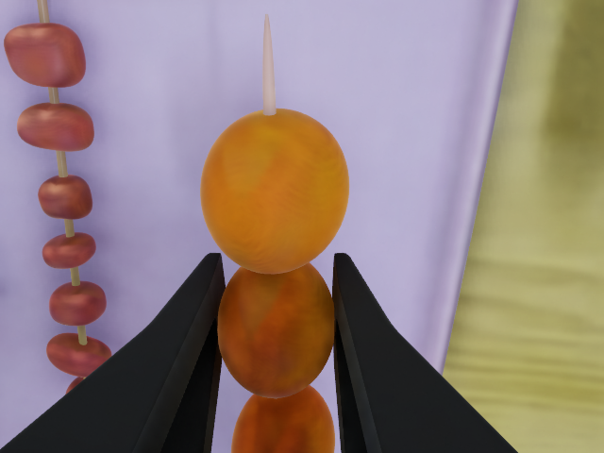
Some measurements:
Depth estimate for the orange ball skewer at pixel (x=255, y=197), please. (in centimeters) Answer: 9.9 centimeters from the camera.
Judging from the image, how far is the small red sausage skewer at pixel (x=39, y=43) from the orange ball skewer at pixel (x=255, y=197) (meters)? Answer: Straight line: 0.081 meters.
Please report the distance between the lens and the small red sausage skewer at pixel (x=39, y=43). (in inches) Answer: It's 5.6 inches away.
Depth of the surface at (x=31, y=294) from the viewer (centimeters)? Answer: The camera is 18.6 centimeters from the surface at (x=31, y=294).
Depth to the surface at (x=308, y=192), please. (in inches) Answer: It's 4.0 inches away.
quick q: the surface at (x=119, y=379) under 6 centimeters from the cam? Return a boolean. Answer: False
